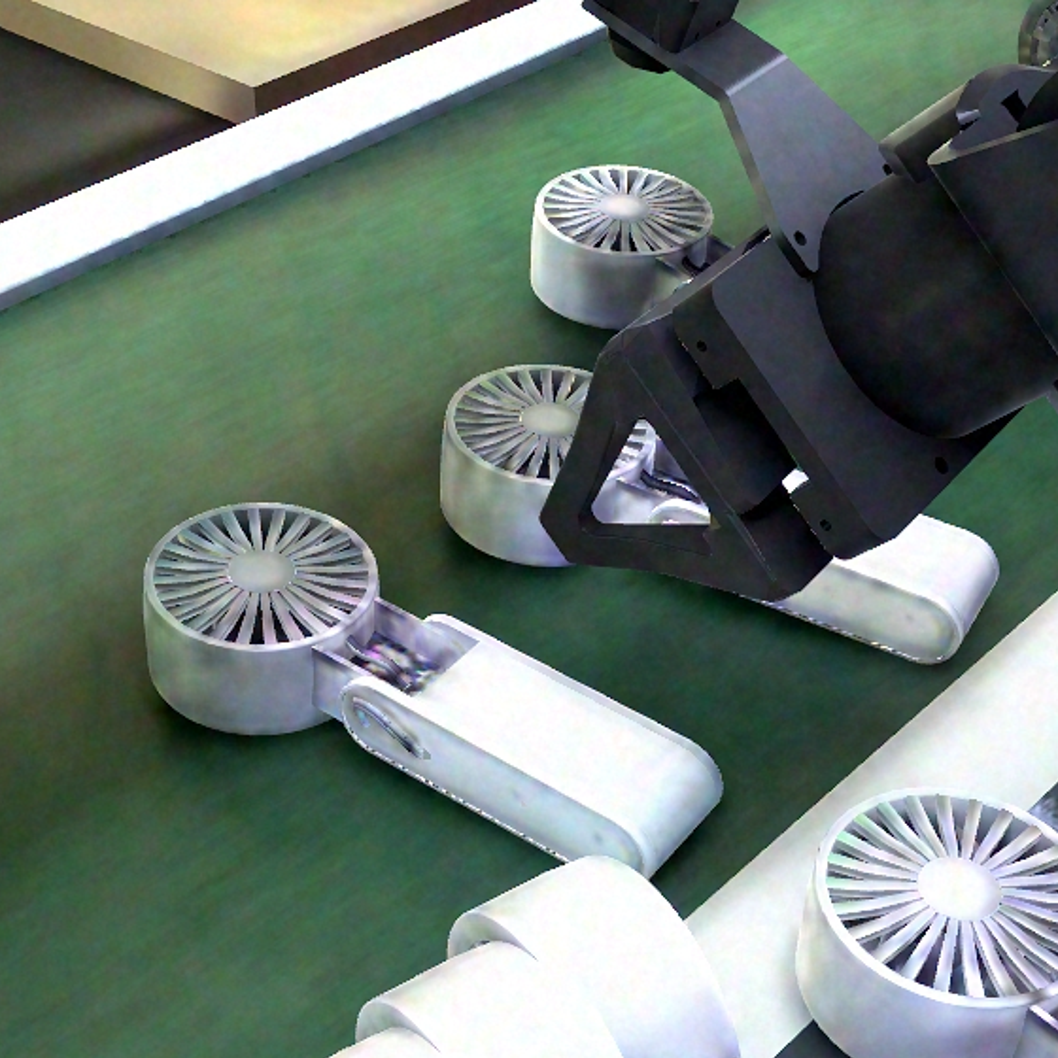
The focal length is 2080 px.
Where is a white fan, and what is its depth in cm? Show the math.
Pixel: (257, 611)
Edge pixels: (143, 574), (721, 793)
Apparent size = √((721 − 143)² + (793 − 574)²) = 618 px
Physical size ≈ 17.3 cm
Distance from the camera = focal length × physical size / apparent size = 2080 × 17.3 / 618 = 58.2 cm
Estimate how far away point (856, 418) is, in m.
0.43
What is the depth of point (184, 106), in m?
0.99
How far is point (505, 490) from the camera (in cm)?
63.3
